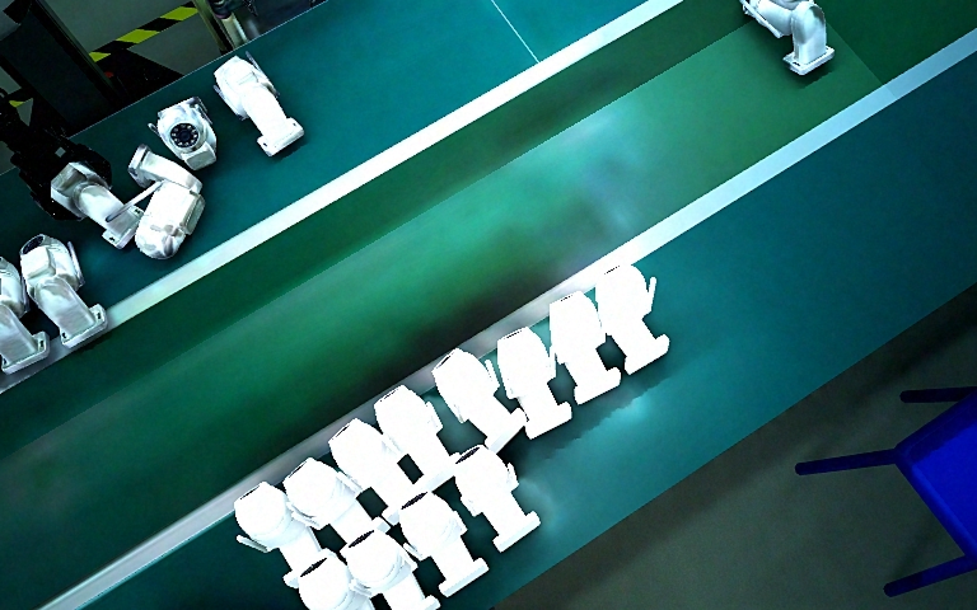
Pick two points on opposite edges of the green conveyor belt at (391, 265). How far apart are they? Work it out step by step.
Real size ≈ 37.5 cm
Edges: (347, 193), (445, 353)
Apparent size = √((445 − 347)² + (353 − 193)²) = 188 px
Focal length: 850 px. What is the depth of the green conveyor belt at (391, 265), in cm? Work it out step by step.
Depth = focal length × real size ÷ apparent size = 850 × 37.5 ÷ 188 = 169.5 cm
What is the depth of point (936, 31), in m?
1.738
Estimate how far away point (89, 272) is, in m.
1.620
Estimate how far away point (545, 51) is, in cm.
174.2
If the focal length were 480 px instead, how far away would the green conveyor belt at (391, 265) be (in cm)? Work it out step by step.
Depth = focal length × real size ÷ apparent size = 480 × 37.5 ÷ 188 = 95.7 cm
